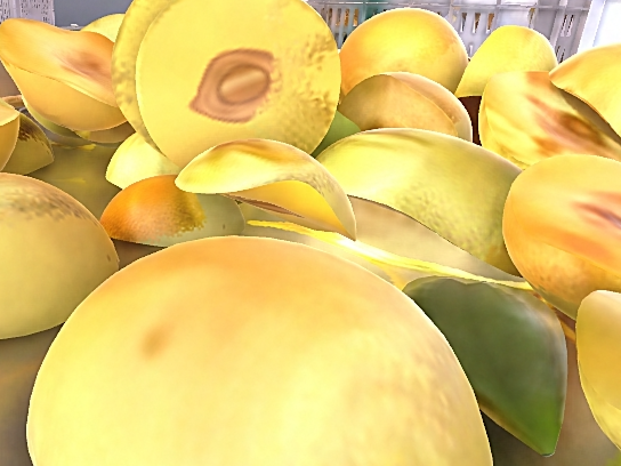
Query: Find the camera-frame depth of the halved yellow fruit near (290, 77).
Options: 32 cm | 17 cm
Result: 17 cm
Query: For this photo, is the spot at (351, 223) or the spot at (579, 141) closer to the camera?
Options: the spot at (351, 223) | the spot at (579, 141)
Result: the spot at (351, 223)
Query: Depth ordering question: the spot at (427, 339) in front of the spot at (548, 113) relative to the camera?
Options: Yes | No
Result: Yes
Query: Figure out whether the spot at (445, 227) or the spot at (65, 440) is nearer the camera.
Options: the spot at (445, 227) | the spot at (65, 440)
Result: the spot at (65, 440)
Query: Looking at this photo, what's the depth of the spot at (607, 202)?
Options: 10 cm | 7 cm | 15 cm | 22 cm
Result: 15 cm
